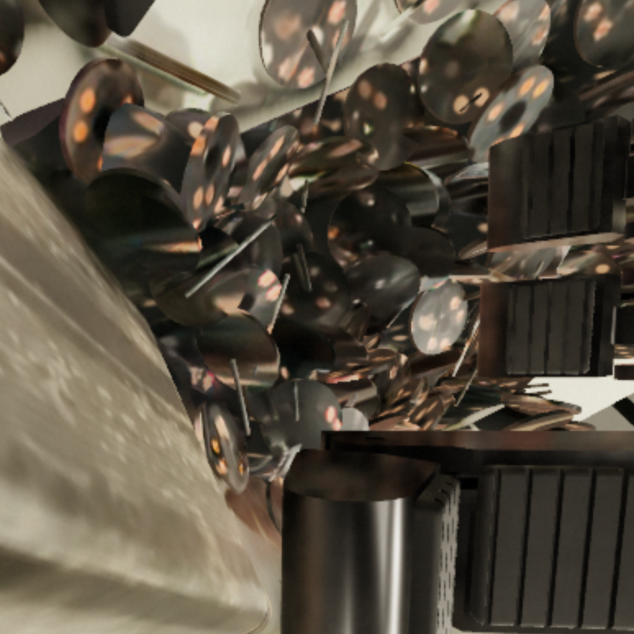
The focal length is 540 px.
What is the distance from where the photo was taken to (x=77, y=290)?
97 mm

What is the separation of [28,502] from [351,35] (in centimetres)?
14.3

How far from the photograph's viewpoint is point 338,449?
0.075 metres

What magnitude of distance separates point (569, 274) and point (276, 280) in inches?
5.42

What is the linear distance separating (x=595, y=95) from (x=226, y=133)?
126 mm

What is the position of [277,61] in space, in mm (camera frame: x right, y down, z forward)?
(-12, -59, 147)

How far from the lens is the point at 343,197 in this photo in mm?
179

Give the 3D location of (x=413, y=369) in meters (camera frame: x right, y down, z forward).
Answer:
(0.034, 0.022, 0.212)

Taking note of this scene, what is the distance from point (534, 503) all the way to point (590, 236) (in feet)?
0.273

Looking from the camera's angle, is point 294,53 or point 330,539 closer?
point 330,539

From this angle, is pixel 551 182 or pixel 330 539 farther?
pixel 551 182

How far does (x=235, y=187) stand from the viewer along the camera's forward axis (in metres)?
0.146

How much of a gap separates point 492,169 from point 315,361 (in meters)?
0.065

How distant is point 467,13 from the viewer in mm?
169

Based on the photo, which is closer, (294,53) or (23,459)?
(23,459)

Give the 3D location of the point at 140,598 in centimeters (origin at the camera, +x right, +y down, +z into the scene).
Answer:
(-2.2, 3.5, 5.9)

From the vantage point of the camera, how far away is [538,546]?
69mm

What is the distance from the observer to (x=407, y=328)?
0.203 metres

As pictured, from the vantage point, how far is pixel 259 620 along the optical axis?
0.300 feet

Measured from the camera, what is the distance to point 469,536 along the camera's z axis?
2.76 inches
